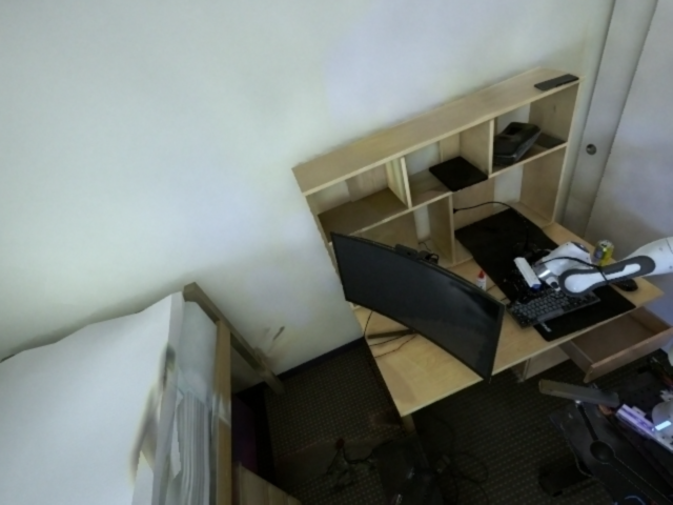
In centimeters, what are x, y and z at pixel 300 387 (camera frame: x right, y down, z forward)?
(-26.2, 97.7, 233.7)

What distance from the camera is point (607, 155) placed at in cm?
177.5

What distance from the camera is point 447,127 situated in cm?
130.6

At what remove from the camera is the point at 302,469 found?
6.408 ft

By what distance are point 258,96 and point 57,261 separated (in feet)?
3.67

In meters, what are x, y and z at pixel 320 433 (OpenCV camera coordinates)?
(-0.104, 1.162, 2.072)

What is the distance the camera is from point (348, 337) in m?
2.35

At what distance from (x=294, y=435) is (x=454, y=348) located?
54.64 inches

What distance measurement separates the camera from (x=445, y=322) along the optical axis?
1217 mm

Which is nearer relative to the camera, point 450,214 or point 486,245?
point 450,214

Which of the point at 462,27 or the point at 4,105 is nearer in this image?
the point at 4,105

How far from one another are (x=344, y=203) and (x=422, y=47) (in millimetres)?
733

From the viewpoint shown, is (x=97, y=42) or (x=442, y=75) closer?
(x=97, y=42)

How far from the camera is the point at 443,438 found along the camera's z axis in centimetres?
186.9

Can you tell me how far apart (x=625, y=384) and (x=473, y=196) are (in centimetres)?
106.0

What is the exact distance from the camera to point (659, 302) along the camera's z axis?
5.805 ft

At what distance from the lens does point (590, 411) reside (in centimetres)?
116.2
